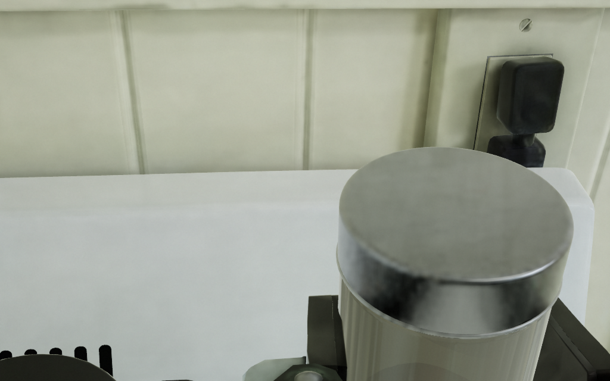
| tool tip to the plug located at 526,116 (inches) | 7.9 |
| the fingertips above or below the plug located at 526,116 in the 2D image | below |
